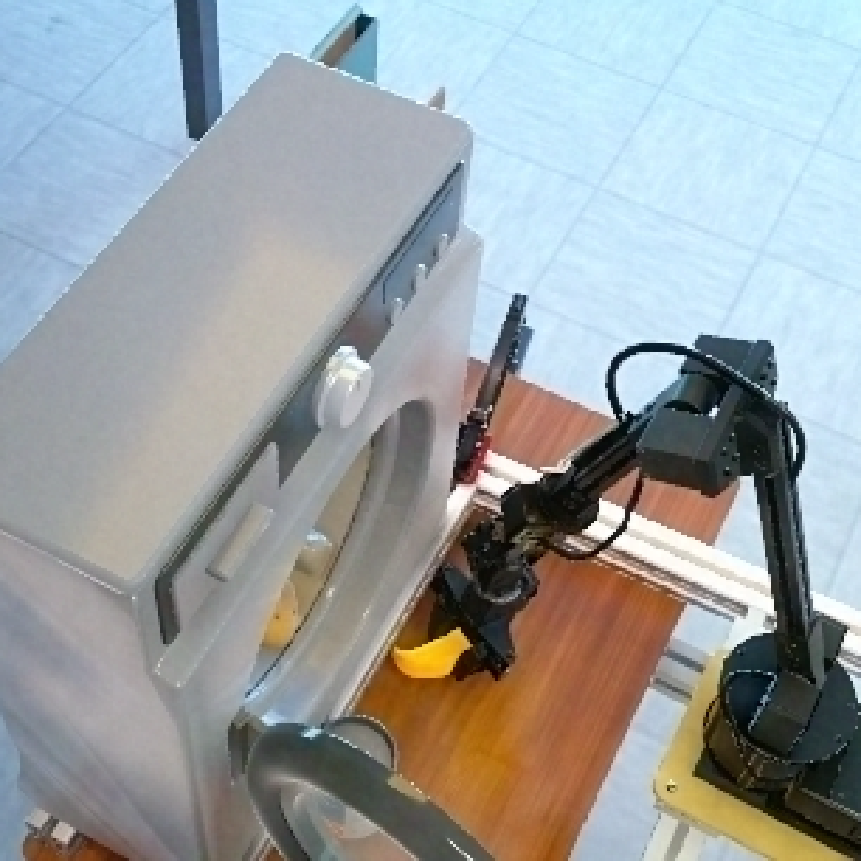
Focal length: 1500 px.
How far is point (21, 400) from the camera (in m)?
0.790
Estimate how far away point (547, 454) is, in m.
1.379
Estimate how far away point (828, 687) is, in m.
1.077
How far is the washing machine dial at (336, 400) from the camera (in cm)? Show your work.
Real span ≈ 4.7 cm
Opposite edges: (323, 427), (357, 358)
Apparent span = √((357 - 323)² + (427 - 358)²) = 77 px
Depth = focal length × real span / apparent span = 1500 × 4.7 / 77 = 91.6 cm
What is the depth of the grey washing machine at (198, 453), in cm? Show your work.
Real span ≈ 49.5 cm
Opposite edges: (19, 753), (412, 98)
Apparent span = √((412 - 19)² + (753 - 98)²) = 764 px
Depth = focal length × real span / apparent span = 1500 × 49.5 / 764 = 97.2 cm
